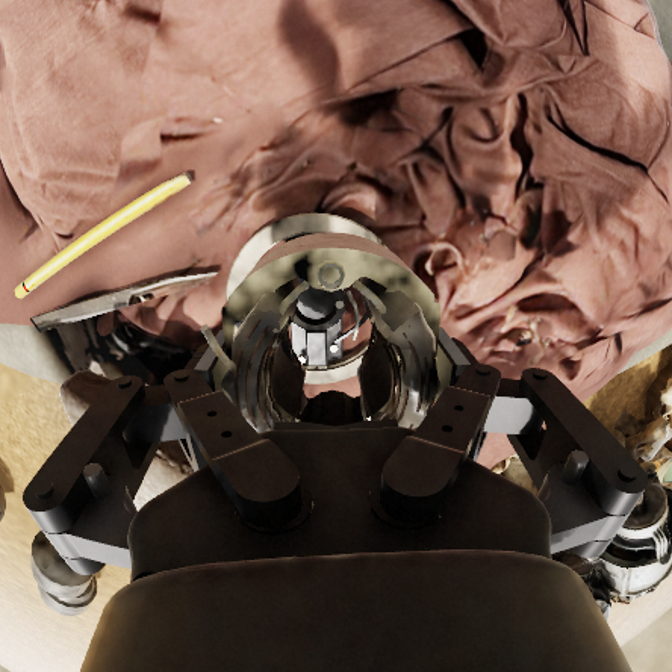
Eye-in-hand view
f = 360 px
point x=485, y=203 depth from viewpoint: 0.21 m
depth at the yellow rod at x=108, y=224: 0.19 m
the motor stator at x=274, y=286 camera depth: 0.12 m
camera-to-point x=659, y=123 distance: 0.18 m
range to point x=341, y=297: 0.22 m
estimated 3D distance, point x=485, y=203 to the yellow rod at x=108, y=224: 0.24 m
